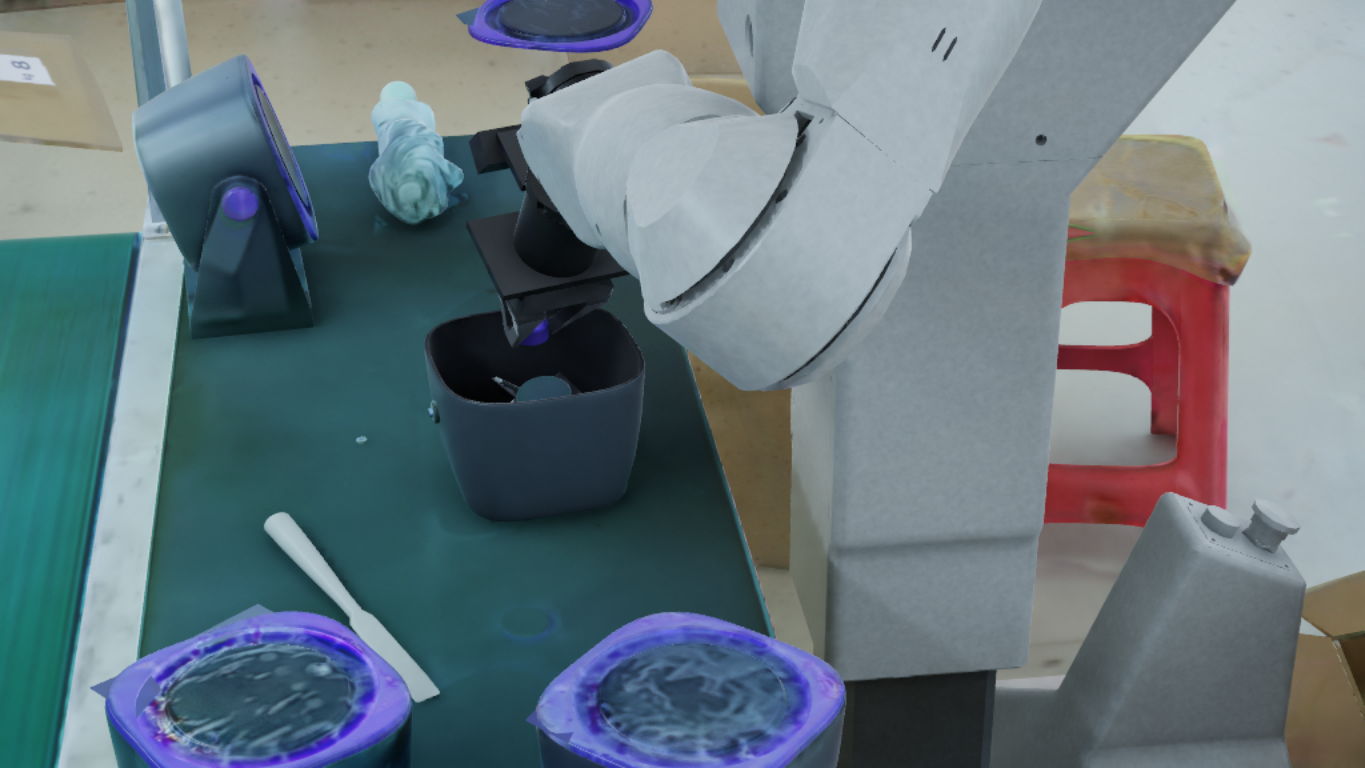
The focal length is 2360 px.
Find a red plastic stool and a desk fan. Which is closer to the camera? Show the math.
Red plastic stool: at (1172, 372), depth: about 322.3 cm
Desk fan: at (212, 210), depth: about 182.3 cm
Comparison: 182.3 < 322.3
Closer: desk fan
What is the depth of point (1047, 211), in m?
1.58
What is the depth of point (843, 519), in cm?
167.2
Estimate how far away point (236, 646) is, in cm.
131.0
